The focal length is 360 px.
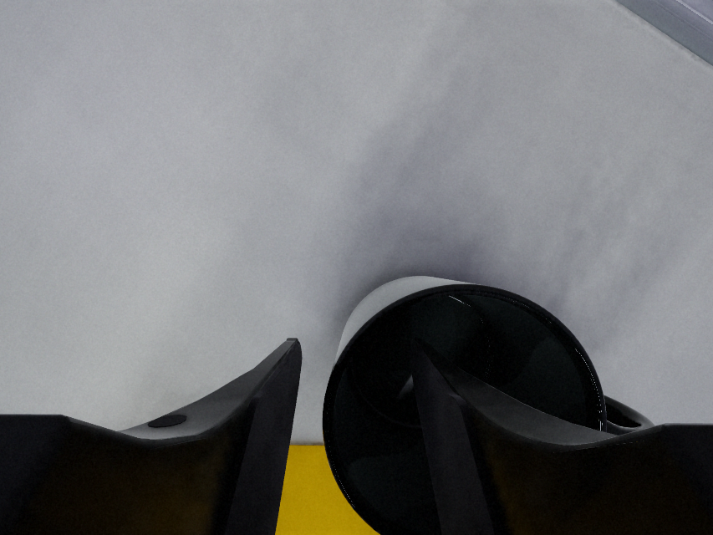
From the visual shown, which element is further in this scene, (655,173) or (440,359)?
(655,173)

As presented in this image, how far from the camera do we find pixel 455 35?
0.196m

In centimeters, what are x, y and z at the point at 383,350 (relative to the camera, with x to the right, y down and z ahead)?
(1.4, 4.5, 19.4)

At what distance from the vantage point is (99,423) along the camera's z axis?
7.96 inches

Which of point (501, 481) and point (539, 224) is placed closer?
point (501, 481)

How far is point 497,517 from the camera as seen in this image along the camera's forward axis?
0.066 meters

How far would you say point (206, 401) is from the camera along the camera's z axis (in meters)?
0.080

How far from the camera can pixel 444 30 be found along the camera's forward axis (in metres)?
0.196

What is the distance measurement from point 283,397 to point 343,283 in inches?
3.76

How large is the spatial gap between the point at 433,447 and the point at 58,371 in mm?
214

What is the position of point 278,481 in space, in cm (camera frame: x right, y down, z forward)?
(-2.4, 6.5, 10.8)

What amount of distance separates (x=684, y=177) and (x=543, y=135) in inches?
3.13

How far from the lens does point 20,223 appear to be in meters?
0.198

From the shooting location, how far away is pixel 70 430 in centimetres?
3.1

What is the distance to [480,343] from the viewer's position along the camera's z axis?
0.194m

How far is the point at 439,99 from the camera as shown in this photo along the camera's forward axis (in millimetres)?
197

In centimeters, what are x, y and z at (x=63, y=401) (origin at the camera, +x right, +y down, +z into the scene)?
(-16.8, 7.7, 20.2)

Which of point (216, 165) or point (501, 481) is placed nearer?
point (501, 481)

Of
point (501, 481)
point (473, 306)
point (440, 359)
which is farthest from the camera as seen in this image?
point (473, 306)

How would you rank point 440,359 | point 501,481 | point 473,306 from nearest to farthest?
1. point 501,481
2. point 440,359
3. point 473,306

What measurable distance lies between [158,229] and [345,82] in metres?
0.132

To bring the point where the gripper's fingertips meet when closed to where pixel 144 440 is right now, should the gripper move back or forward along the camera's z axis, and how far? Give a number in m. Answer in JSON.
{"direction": "back", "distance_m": 0.095}

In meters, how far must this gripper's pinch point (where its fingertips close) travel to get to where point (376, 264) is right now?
0.069

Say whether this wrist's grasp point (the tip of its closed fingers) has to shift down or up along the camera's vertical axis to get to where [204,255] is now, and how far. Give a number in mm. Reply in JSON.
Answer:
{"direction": "up", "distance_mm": 33}

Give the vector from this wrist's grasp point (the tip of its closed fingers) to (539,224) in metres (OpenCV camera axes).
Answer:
(0.101, -0.050, 0.062)

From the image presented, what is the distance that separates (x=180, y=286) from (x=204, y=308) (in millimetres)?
18

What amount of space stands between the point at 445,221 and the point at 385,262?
0.040m
